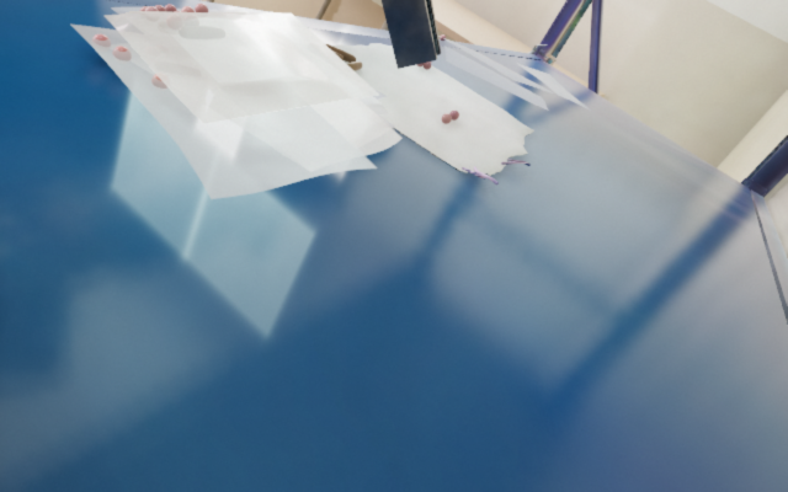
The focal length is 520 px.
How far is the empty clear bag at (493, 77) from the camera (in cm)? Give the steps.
Real span ≈ 11.1 cm
Opposite edges: (445, 53), (545, 103)
Span in the image = √((545 - 445)² + (103 - 53)²) = 112 px
Depth = focal length · real span / span in the image = 520 · 11.1 / 112 = 51.5 cm
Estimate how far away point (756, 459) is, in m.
0.186
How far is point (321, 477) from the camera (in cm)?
10.6
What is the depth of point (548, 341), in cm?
18.5
